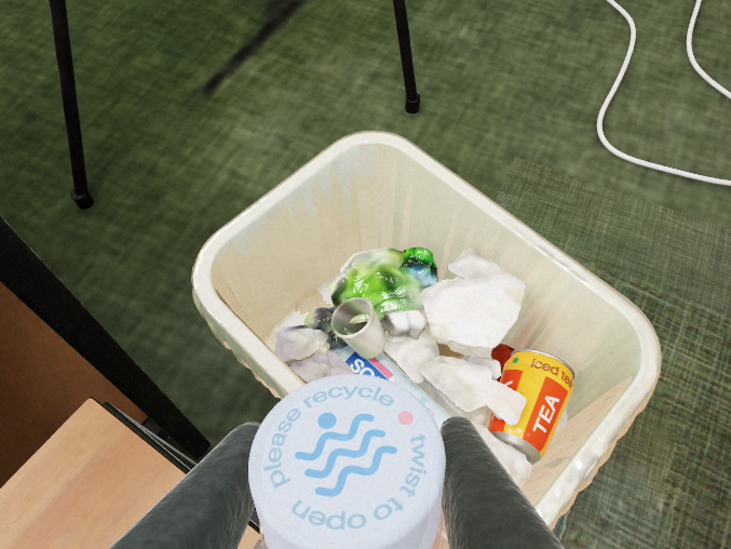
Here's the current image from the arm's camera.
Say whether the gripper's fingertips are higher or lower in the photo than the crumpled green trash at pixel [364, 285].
lower
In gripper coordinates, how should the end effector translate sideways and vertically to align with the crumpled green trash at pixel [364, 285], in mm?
15 mm left and 90 mm down
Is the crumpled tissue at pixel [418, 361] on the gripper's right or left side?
right
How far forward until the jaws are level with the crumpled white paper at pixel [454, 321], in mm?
approximately 381 mm
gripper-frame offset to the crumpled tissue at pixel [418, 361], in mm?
34 mm right, 151 mm down and 410 mm forward
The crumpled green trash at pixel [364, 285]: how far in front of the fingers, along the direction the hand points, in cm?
approximately 44 cm
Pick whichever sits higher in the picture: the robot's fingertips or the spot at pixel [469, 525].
the robot's fingertips
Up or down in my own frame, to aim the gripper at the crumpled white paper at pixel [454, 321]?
down
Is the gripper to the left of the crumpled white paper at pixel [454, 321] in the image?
yes
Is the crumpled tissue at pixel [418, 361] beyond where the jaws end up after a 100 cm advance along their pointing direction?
no
